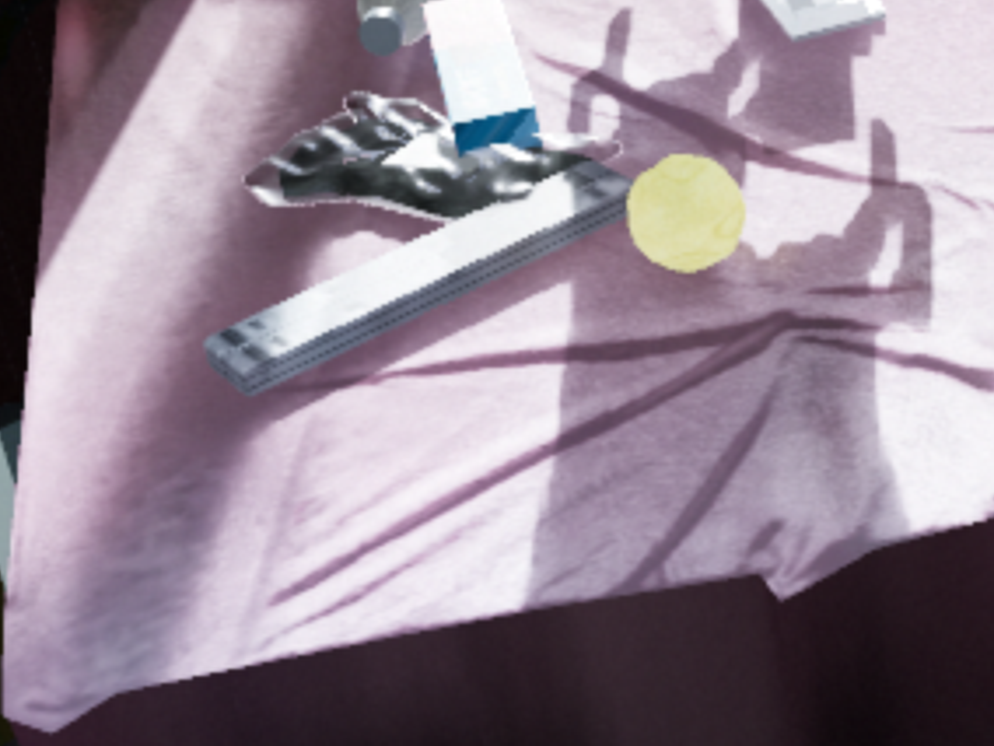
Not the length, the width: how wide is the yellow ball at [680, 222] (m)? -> Around 0.07 m across.
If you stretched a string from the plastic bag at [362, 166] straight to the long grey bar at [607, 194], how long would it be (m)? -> It's about 0.18 m.
